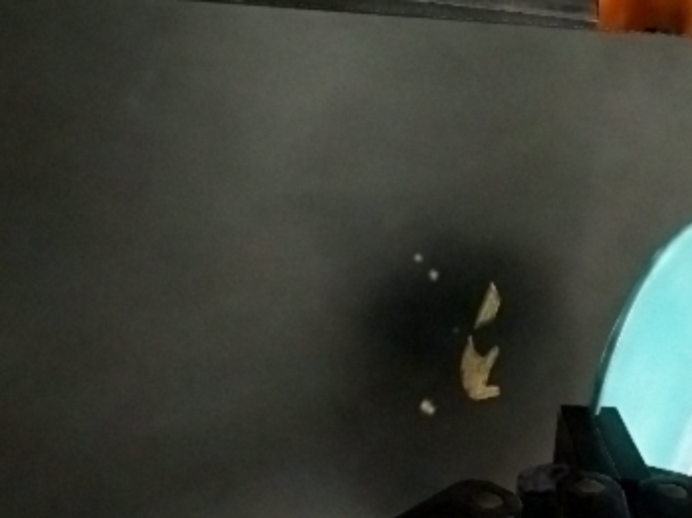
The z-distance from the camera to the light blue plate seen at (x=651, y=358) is 189 millimetres.
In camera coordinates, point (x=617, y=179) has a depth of 246 millimetres.
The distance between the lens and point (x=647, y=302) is 179 millimetres.
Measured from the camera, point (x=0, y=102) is 143 millimetres away.
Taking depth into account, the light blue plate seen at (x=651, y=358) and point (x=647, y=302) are 20 millimetres apart.
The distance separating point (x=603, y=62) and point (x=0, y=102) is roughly 178 millimetres.
